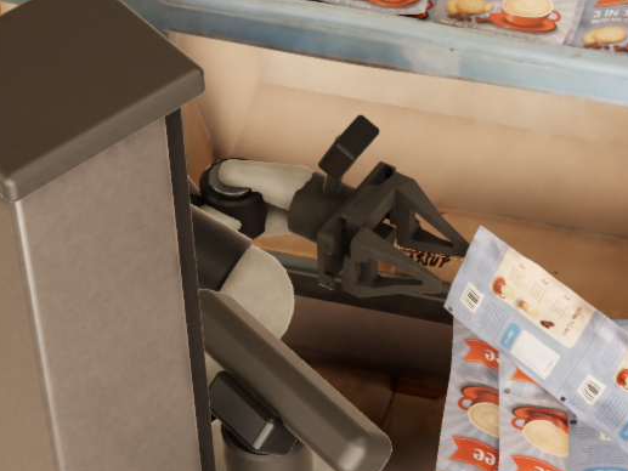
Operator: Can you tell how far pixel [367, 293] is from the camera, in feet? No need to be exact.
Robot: approx. 7 feet
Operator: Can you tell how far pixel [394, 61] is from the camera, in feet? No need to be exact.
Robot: approx. 8 feet
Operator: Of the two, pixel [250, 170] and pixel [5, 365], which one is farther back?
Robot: pixel [250, 170]
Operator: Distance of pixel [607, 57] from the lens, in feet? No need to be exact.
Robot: approx. 8 feet
